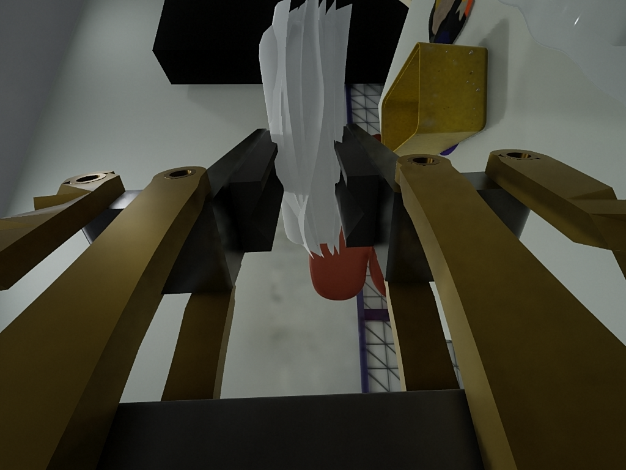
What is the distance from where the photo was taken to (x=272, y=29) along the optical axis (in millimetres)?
82

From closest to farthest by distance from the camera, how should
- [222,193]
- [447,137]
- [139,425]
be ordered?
[139,425] < [222,193] < [447,137]

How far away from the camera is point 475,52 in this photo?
1.267 feet

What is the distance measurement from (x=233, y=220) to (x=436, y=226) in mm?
49

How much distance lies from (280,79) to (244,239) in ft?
0.168

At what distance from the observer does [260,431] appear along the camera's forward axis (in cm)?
1.9

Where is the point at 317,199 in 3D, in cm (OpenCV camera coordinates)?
(0.2, -1.5, 11.5)

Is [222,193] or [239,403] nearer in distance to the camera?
[239,403]

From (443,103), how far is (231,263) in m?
0.426

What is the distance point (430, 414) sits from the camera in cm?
1.9

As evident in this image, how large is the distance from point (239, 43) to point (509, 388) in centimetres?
200.9

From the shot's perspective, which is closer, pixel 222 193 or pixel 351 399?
pixel 351 399

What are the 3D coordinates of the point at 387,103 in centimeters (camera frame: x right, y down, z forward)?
(15.7, -27.7, 57.7)

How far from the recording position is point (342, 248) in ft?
2.960

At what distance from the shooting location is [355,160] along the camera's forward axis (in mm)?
76

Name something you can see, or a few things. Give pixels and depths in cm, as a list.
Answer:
- yellow box (448,112): 38.7 cm

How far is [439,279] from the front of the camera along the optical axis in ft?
0.091

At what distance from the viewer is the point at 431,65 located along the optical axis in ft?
1.256
